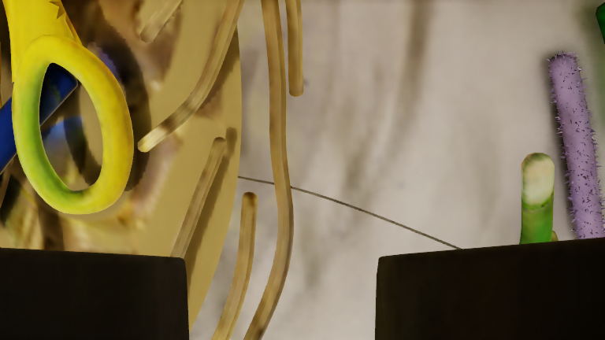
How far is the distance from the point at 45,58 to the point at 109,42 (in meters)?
0.016

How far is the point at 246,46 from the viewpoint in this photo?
190 mm

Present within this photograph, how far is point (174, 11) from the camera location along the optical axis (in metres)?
0.147

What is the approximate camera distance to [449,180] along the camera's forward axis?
7.97 inches

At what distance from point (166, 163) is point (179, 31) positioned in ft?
0.095

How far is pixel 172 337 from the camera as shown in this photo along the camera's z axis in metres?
0.072

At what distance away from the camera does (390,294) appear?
0.067 meters

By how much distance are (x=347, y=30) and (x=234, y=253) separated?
0.070 m

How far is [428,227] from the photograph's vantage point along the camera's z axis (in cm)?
20.6

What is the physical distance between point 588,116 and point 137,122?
0.387 ft

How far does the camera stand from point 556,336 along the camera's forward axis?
29 millimetres

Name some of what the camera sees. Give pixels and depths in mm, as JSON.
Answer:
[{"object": "purple pipe cleaner", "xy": [564, 83], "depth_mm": 188}, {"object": "yellow handled scissors", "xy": [54, 39], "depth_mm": 147}, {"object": "green curved stalk", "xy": [532, 208], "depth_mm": 172}]

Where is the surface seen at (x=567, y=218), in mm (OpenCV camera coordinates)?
(77, 14, 207)

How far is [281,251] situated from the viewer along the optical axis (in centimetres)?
12.8

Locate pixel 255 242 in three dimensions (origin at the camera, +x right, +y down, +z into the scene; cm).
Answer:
(-1.3, 2.1, 20.4)

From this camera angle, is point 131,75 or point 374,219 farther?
point 374,219

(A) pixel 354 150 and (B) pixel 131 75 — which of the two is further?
(A) pixel 354 150

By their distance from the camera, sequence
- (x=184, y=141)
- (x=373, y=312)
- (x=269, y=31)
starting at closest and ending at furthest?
(x=269, y=31) → (x=184, y=141) → (x=373, y=312)
